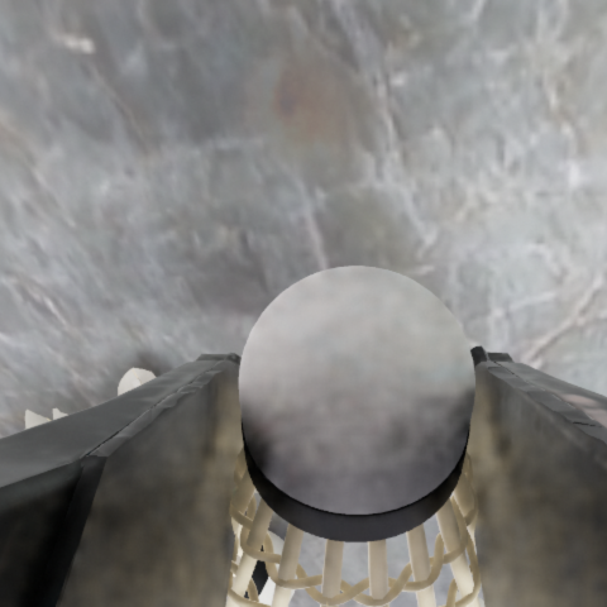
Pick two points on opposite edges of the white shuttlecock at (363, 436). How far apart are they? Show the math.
True span ≈ 2.4 cm
Edge pixels: (242, 436), (469, 436)
Apparent span = 469 − 242 = 227 px
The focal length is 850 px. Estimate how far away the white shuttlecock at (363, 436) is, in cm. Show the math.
Distance from the camera = focal length × true span ÷ apparent span = 850 × 2.4 ÷ 227 = 9.0 cm
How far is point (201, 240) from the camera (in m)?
0.18
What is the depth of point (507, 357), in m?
0.12
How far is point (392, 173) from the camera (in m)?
0.16
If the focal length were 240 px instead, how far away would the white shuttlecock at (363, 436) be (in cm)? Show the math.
Distance from the camera = focal length × true span ÷ apparent span = 240 × 2.4 ÷ 227 = 2.5 cm
